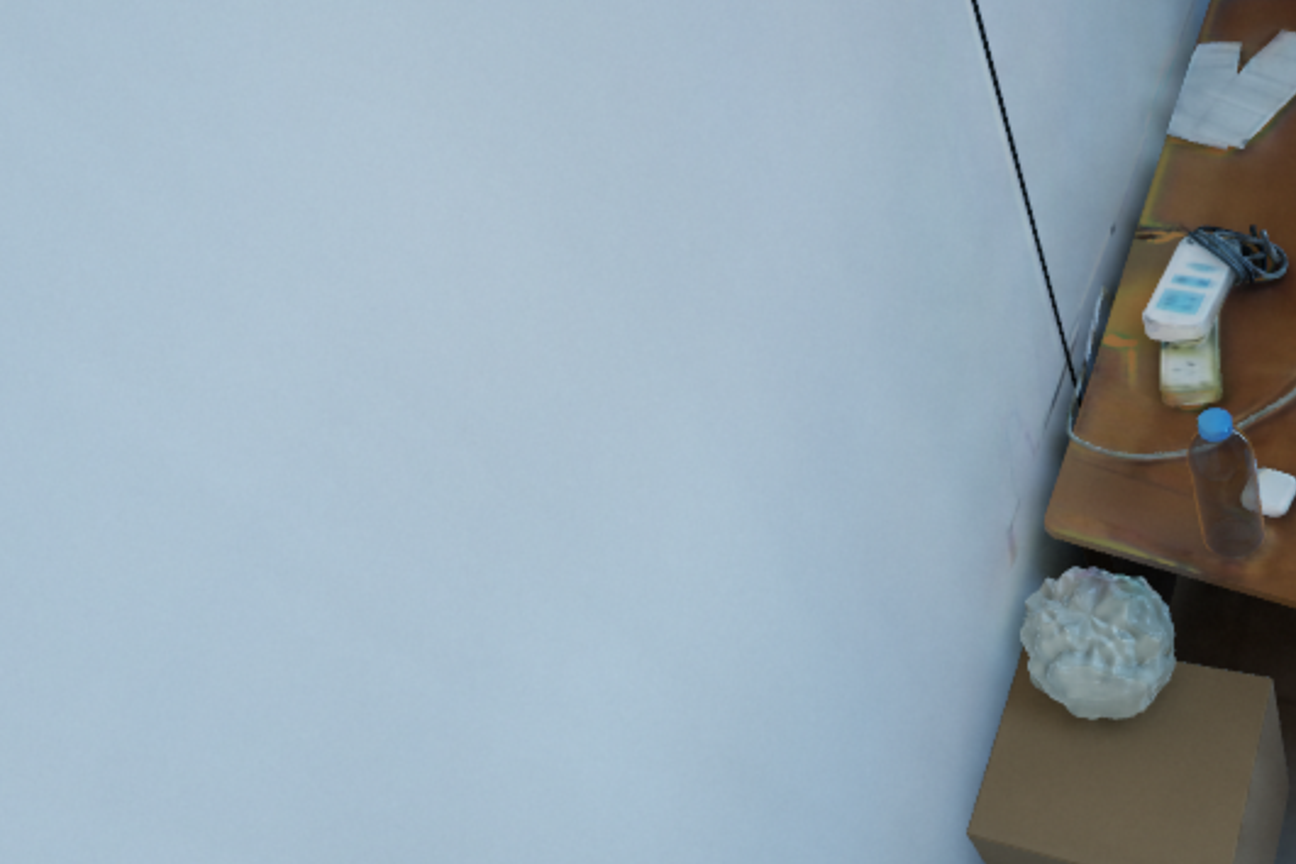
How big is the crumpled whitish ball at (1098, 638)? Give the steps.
Actual span ≈ 17.3 cm
Endpoints: (1098, 568), (1098, 717)
Span in the image = 717 - 568 = 149 px
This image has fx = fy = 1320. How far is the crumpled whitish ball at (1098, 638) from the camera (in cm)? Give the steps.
Distance from the camera = focal length * actual span / span in the image = 1320 * 17.3 / 149 = 153.3 cm
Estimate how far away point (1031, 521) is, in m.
1.654
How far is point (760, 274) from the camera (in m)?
1.017
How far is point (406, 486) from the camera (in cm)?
73.2
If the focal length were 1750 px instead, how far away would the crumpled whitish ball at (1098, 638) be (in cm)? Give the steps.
Distance from the camera = focal length * actual span / span in the image = 1750 * 17.3 / 149 = 203.2 cm
